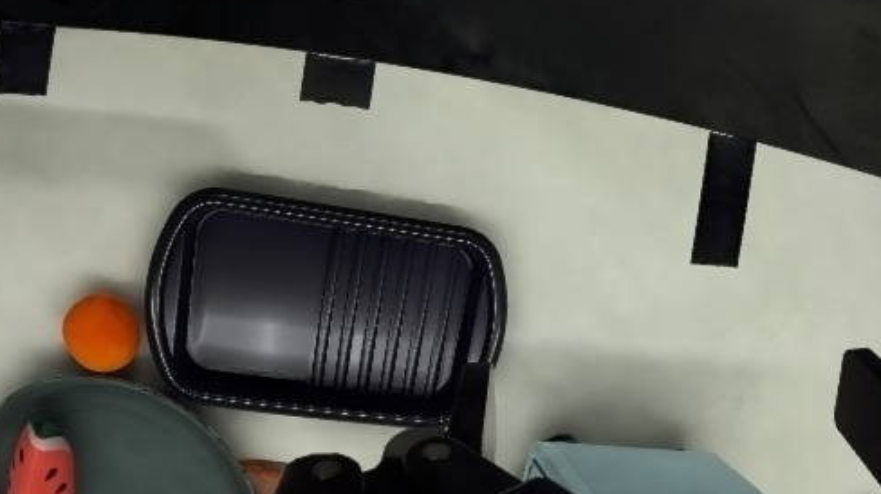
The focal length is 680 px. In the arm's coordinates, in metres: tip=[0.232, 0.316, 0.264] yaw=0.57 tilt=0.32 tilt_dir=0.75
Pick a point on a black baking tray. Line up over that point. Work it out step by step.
Black baking tray: pixel (255, 262)
Spot straight below the gripper: (434, 201)
Error right in the picture ~ -0.133 m
Error up in the picture ~ -0.032 m
Picture right, in the arm's axes = (cos(yaw), sin(yaw)) = (cos(0.57), sin(0.57)) = (0.842, 0.540)
Picture up, in the arm's axes = (-sin(yaw), cos(yaw)) = (-0.540, 0.842)
Move = error right * picture right + error up * picture up = -0.133 * (0.842, 0.540) + (-0.032) * (-0.540, 0.842) = (-0.095, -0.099) m
Target = tip + move = (0.232, 0.316) + (-0.095, -0.099) = (0.137, 0.217) m
Distance to move = sqrt((-0.095)**2 + (-0.099)**2) = 0.137 m
Lined up before the move (within 0.02 m)? 0.137 >= 0.02, so no
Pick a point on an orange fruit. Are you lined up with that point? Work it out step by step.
Orange fruit: pixel (103, 348)
Spot straight below the gripper: (434, 201)
Error right in the picture ~ -0.242 m
Error up in the picture ~ -0.070 m
Picture right, in the arm's axes = (cos(yaw), sin(yaw)) = (cos(0.57), sin(0.57)) = (0.842, 0.540)
Picture up, in the arm's axes = (-sin(yaw), cos(yaw)) = (-0.540, 0.842)
Move = error right * picture right + error up * picture up = -0.242 * (0.842, 0.540) + (-0.070) * (-0.540, 0.842) = (-0.166, -0.190) m
Target = tip + move = (0.232, 0.316) + (-0.166, -0.190) = (0.066, 0.126) m
Distance to move = sqrt((-0.166)**2 + (-0.190)**2) = 0.252 m
Lined up (within 0.02 m)? 0.252 >= 0.02, so no
